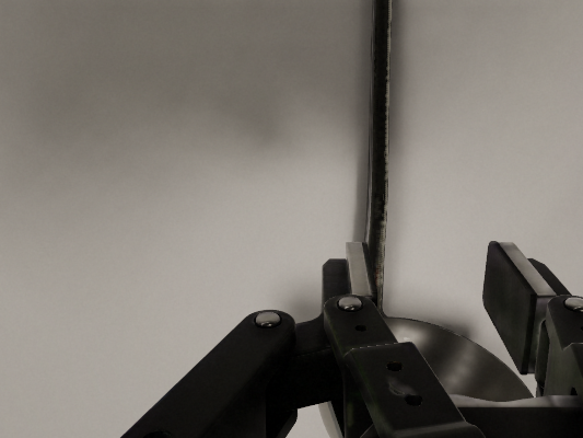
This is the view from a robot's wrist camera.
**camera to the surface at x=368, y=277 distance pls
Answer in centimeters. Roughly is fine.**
Approximately 14 centimeters.

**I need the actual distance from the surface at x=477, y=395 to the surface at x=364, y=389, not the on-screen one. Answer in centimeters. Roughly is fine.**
About 18 centimeters apart.

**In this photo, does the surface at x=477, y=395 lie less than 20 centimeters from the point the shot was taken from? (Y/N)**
N.

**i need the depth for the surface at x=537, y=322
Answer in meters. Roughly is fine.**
Somewhere near 0.13 meters.

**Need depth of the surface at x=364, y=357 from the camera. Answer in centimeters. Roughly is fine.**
About 9 centimeters from the camera.

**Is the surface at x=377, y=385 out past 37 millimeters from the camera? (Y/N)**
Y.

